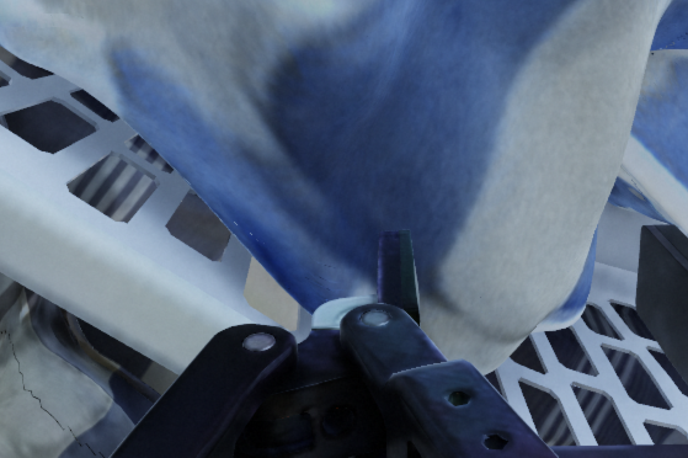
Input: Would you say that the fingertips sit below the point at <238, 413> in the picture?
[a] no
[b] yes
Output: a
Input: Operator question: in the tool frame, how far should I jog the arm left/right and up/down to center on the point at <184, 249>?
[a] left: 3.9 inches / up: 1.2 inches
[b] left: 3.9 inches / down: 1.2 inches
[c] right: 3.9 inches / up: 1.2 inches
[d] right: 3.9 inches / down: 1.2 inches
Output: b
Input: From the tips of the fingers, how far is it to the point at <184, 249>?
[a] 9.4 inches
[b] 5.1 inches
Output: b
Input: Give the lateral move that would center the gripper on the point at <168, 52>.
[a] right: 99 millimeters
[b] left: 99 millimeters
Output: b
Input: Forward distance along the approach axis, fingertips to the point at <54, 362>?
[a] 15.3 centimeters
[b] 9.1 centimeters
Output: a
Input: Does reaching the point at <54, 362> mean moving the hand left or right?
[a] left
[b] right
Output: a
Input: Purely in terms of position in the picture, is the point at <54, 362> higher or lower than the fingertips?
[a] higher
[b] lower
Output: b
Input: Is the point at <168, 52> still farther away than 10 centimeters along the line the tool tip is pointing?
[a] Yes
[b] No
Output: b
